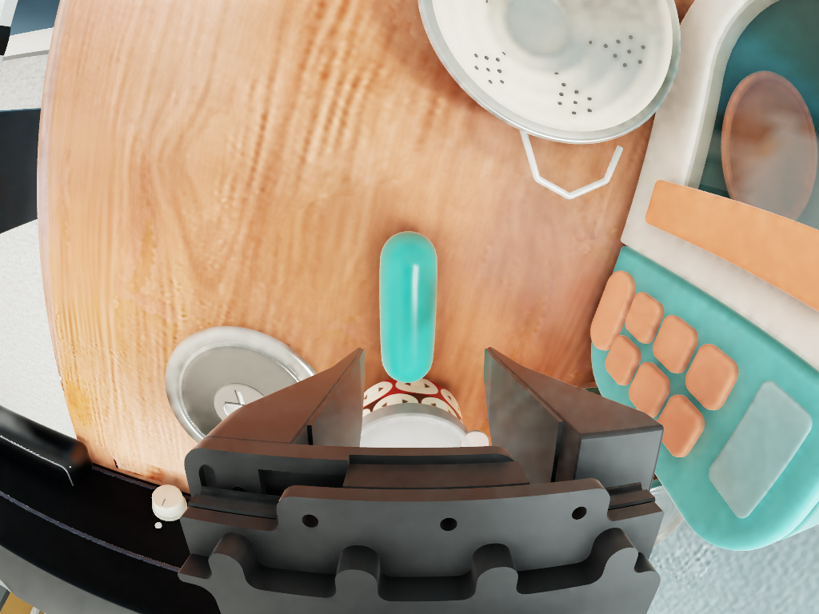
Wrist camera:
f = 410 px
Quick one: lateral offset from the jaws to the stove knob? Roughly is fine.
Looks like 7 in left.

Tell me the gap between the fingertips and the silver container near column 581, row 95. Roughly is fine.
Distance is 5 in.

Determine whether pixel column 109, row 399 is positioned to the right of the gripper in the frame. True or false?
false

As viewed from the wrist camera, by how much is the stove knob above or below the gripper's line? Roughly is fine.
5 in down.

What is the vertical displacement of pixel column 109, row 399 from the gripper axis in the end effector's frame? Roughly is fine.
Moving 2 in down aligns it.

